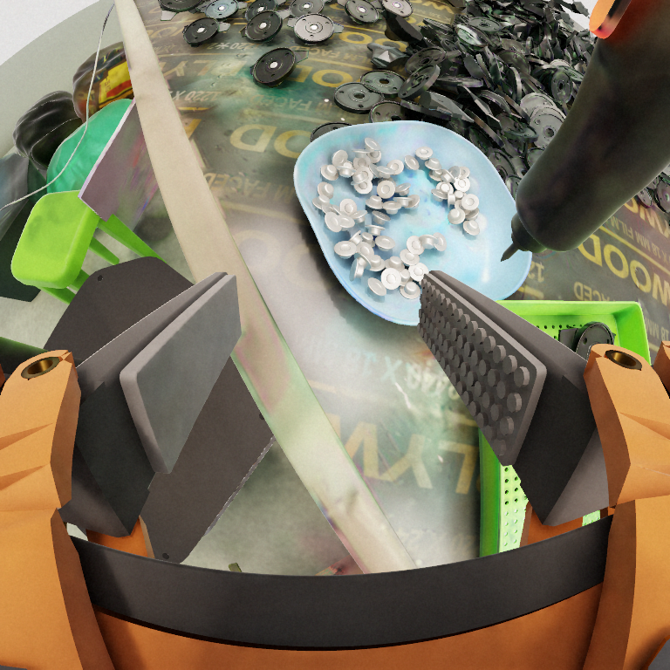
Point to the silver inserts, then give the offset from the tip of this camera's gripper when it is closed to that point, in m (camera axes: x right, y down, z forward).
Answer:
(362,176), offset (0.020, -0.093, 0.095)

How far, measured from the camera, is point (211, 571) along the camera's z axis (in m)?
0.016

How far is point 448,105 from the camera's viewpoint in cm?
18.4

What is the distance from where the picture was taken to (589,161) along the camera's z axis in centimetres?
6.3

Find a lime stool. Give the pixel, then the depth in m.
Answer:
(47, 265), 0.499 m

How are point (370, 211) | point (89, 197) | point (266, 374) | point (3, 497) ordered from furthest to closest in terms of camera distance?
point (89, 197)
point (370, 211)
point (266, 374)
point (3, 497)

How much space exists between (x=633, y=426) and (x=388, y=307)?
16.6cm

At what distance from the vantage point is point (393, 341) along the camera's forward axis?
196 mm

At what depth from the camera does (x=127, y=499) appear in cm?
3.9

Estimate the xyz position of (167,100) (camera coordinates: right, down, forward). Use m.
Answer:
(-0.155, -0.217, 0.228)

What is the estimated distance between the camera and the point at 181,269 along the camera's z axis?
94.8 cm

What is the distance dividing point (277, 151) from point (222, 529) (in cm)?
93.9

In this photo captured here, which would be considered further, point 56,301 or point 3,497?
point 56,301

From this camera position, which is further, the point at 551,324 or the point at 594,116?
the point at 551,324

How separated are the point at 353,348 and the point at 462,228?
0.379ft

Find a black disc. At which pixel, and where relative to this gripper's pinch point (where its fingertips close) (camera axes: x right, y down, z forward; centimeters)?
(348,99), offset (1.4, -18.9, 12.6)

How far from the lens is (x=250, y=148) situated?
0.727 feet

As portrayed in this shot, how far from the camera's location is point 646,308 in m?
0.217

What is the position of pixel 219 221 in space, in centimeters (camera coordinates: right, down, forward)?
(-7.6, -7.5, 20.1)

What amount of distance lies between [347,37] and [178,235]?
0.973 feet
